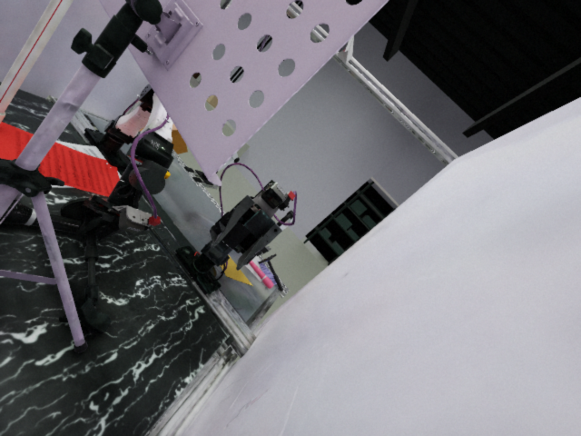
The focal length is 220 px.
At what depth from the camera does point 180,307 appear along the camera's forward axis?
0.631 m

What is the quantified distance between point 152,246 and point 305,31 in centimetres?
73.4

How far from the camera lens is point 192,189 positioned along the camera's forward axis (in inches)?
48.97

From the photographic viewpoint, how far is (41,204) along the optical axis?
1.021 ft

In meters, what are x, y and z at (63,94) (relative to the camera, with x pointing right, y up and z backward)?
(-0.277, 0.150, -0.266)

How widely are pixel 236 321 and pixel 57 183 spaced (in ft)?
2.069

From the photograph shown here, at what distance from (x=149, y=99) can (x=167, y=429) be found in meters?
0.834

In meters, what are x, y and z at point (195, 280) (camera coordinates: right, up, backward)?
(-0.329, -0.216, -0.756)

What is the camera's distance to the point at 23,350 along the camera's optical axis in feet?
1.156

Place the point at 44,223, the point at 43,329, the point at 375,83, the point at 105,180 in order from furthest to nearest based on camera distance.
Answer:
the point at 375,83, the point at 105,180, the point at 43,329, the point at 44,223

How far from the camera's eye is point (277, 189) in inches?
17.26

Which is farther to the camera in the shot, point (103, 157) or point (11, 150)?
point (103, 157)

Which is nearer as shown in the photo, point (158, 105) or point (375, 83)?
point (158, 105)

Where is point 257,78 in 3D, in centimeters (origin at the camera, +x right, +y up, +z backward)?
(-3.6, 15.0, -23.4)

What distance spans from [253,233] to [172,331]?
366 millimetres

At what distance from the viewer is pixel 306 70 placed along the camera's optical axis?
214 mm

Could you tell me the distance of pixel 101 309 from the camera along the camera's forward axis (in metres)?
0.476

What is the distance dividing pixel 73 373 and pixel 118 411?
0.101 metres

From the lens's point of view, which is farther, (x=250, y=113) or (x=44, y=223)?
(x=44, y=223)

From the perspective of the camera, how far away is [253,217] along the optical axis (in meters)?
0.443

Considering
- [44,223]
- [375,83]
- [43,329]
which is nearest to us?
[44,223]

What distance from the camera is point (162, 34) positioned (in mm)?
285

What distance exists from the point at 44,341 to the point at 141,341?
0.159 m
